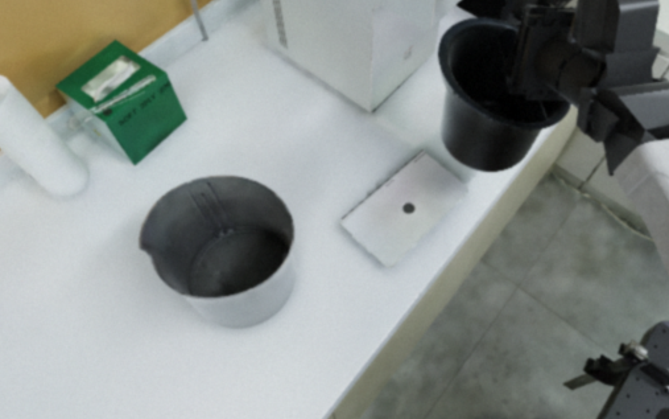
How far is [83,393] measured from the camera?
2.381 feet

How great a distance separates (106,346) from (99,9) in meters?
0.492

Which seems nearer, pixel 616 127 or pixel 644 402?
pixel 616 127

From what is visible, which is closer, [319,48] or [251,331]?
[251,331]

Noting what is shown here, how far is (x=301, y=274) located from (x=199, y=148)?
273 millimetres

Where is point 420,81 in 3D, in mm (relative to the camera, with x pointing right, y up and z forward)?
(152, 226, 928)

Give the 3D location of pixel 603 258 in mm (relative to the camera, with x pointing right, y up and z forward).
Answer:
(843, -149, 1665)

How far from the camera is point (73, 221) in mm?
834

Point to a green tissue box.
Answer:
(141, 97)

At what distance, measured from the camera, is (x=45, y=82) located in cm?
84.2

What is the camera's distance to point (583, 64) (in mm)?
485

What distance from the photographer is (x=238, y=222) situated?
0.791 m

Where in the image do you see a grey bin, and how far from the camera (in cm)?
(219, 241), 79.9 cm

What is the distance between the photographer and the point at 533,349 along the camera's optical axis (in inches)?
61.26

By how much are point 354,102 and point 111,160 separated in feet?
1.311

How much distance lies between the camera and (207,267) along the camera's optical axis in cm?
78.2

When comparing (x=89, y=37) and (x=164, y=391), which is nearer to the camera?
(x=164, y=391)

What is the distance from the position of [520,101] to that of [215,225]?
440 mm

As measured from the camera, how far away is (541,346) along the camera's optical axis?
1558 mm
